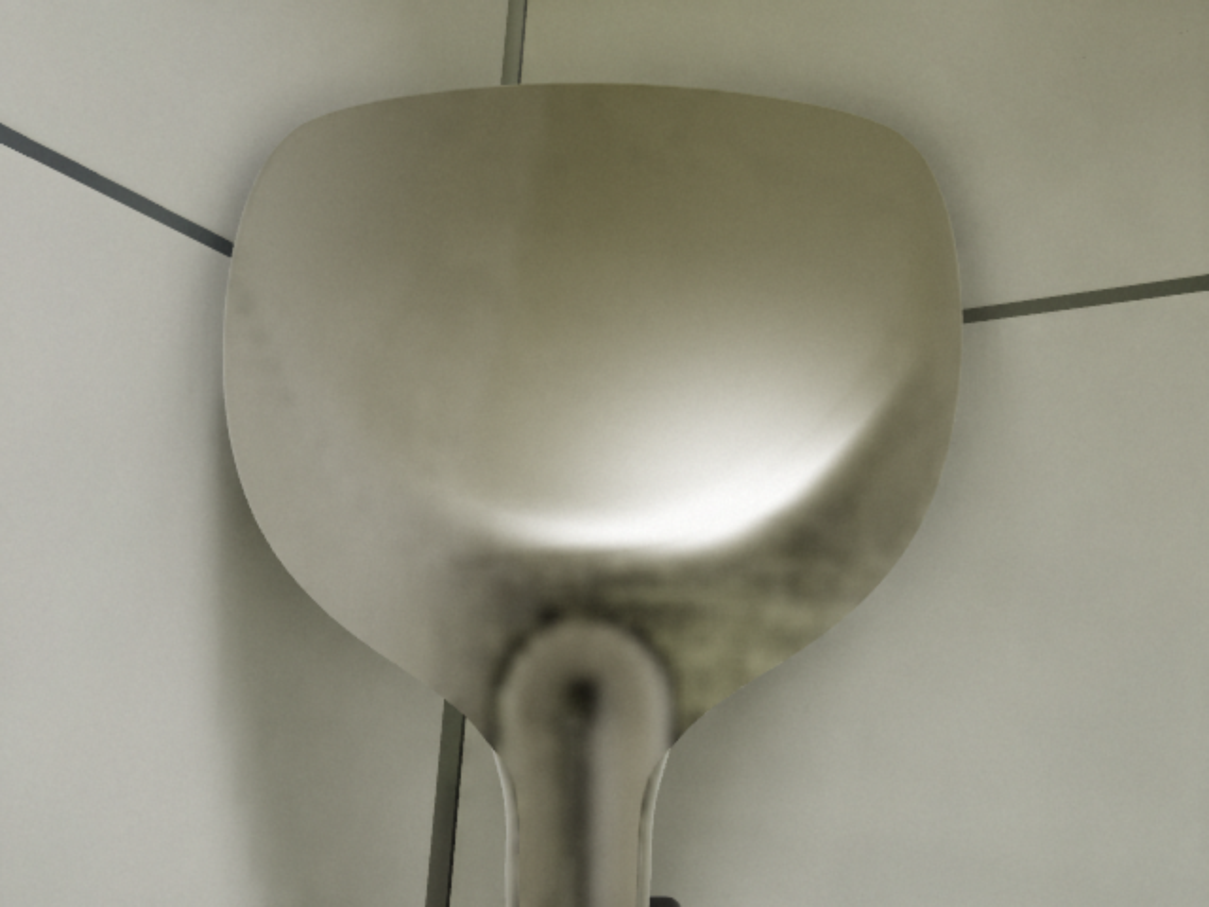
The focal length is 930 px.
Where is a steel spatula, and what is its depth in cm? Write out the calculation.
Position in the image: (439, 367)
Opposite edges: (245, 495), (935, 495)
Apparent size = 935 - 245 = 690 px
Real size ≈ 7.6 cm
Distance = focal length × real size / apparent size = 930 × 7.6 / 690 = 10.2 cm
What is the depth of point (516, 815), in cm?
9.3
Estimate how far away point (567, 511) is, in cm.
9.5
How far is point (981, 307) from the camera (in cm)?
14.4
